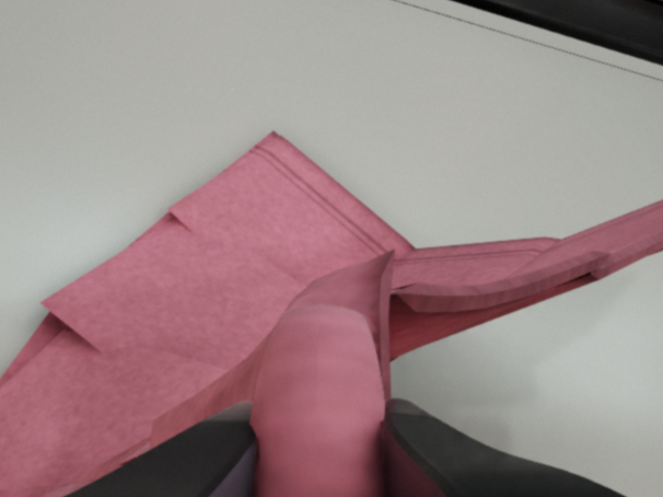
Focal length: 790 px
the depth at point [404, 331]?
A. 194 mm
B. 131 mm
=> B
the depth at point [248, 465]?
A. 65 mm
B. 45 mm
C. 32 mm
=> A
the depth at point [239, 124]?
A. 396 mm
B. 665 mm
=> A
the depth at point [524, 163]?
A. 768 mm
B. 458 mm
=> B
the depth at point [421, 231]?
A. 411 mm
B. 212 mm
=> A
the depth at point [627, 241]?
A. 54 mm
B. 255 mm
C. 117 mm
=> B
